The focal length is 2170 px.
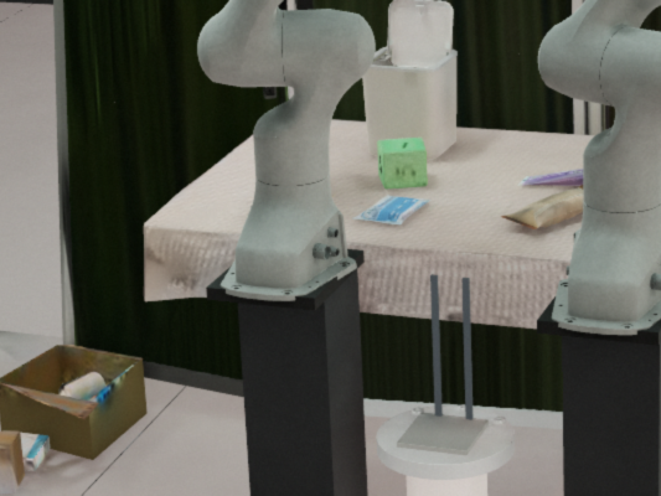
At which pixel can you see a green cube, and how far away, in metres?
[398, 160], 3.577 metres

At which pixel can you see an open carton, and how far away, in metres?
(72,418), 4.334 metres

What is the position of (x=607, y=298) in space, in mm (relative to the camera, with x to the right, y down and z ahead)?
(376, 68, 2952)

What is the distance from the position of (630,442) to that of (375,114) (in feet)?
2.923

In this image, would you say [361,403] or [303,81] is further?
[361,403]

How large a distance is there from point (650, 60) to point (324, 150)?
0.532m

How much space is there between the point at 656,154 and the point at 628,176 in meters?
0.050

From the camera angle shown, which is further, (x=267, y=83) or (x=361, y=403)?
(x=361, y=403)

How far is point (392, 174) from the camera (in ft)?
11.760

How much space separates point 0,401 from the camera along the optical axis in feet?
14.556

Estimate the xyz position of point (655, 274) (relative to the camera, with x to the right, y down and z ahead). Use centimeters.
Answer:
(44.7, 3.7, 298.3)

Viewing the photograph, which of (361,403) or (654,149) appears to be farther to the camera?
(361,403)

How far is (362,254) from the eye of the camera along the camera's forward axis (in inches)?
129.03

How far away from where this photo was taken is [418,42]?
3.780 meters

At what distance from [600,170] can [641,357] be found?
10.73 inches

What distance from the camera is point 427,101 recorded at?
3.681 metres

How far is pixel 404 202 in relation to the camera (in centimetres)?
348.2

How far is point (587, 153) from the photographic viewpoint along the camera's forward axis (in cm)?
299.4

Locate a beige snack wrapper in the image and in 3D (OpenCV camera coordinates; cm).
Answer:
(553, 203), at (34.9, -6.9, 338.8)

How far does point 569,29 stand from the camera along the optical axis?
9.743ft
